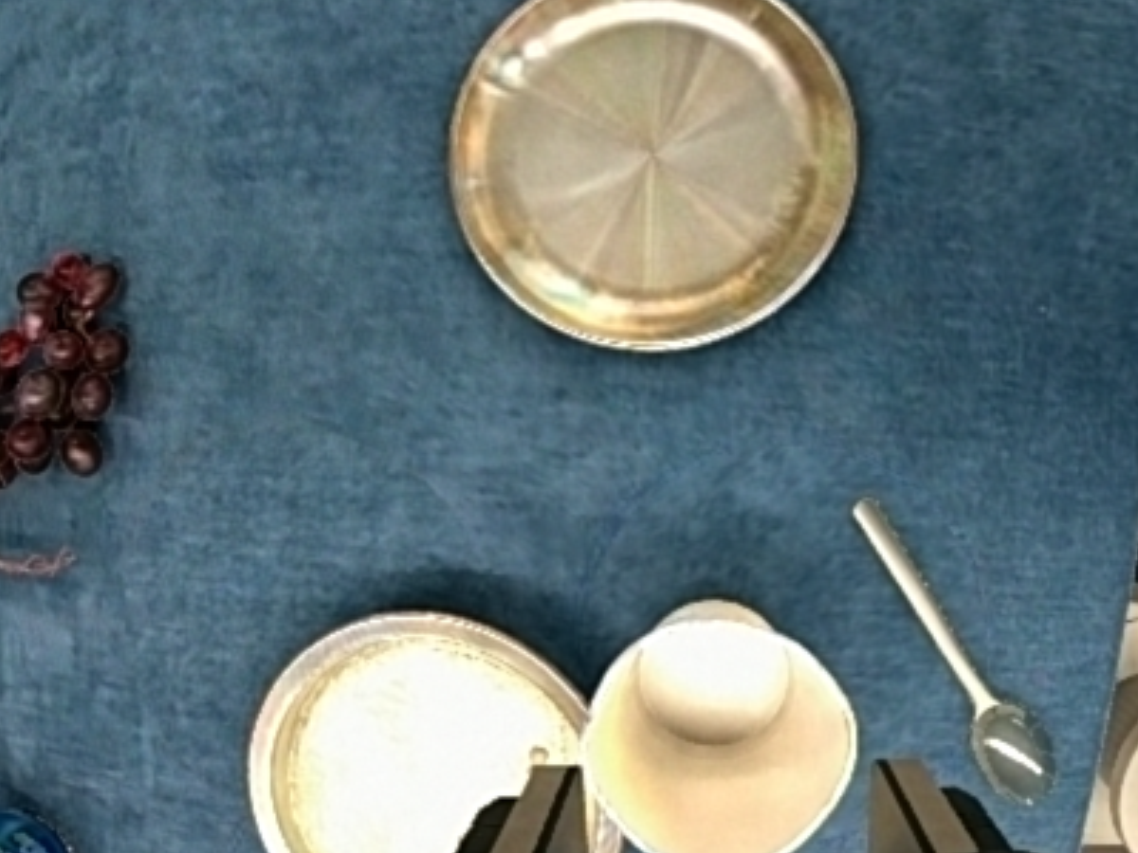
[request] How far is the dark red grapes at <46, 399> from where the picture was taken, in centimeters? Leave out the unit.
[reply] 32
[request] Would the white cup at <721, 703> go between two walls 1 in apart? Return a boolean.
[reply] false
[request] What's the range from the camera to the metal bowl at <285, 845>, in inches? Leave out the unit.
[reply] 14
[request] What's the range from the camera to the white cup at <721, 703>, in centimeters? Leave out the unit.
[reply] 37
